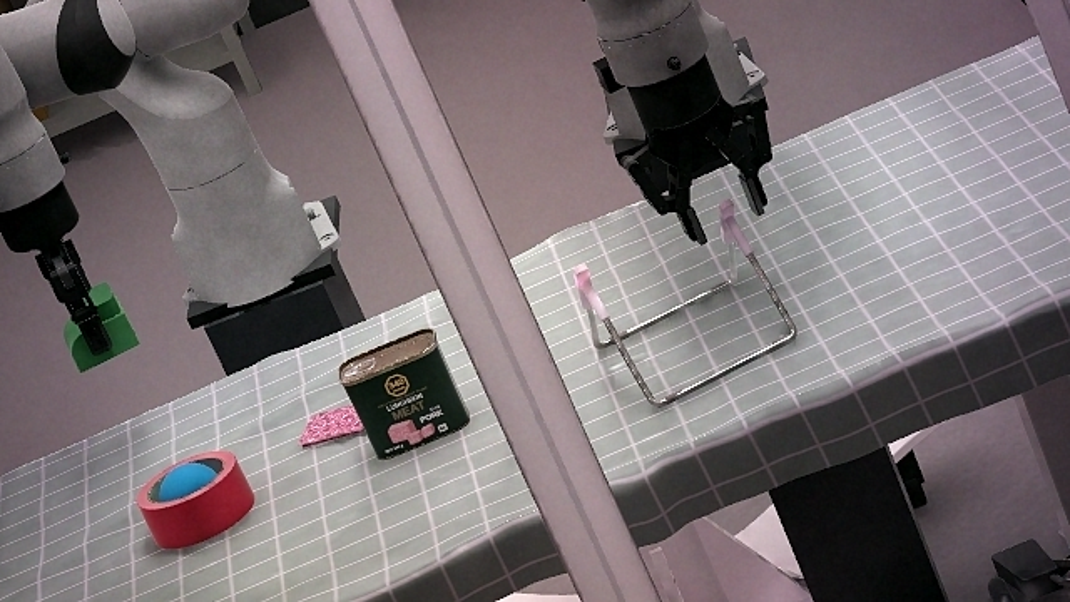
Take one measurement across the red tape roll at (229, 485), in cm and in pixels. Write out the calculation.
Real size ≈ 10.0 cm
Opposite edges: (147, 524), (243, 475)
Apparent size = √((243 - 147)² + (524 - 475)²) = 108 px
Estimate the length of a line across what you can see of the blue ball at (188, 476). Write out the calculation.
Real size ≈ 4.9 cm
Opposite edges: (160, 491), (208, 467)
Apparent size = √((208 - 160)² + (491 - 467)²) = 54 px
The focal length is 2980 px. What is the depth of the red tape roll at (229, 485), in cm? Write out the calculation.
Distance from the camera = focal length · real size / apparent size = 2980 · 10.0 / 108 = 275.9 cm
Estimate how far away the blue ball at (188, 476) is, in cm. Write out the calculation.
Distance from the camera = focal length · real size / apparent size = 2980 · 4.9 / 54 = 270.4 cm
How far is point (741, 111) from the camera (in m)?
2.654
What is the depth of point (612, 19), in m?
2.570
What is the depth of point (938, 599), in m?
3.406
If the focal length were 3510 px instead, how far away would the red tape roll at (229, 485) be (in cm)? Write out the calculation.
Distance from the camera = focal length · real size / apparent size = 3510 · 10.0 / 108 = 325.0 cm
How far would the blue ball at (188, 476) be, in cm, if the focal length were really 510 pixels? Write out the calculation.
Distance from the camera = focal length · real size / apparent size = 510 · 4.9 / 54 = 46.3 cm
